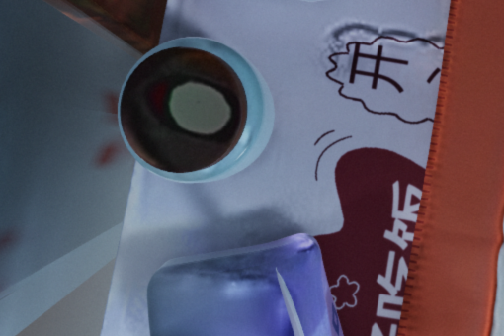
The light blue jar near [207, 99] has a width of 12 centimetres.
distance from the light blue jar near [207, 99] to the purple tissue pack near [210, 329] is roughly 19 centimetres
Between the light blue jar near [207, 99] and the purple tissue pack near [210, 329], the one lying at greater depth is the purple tissue pack.
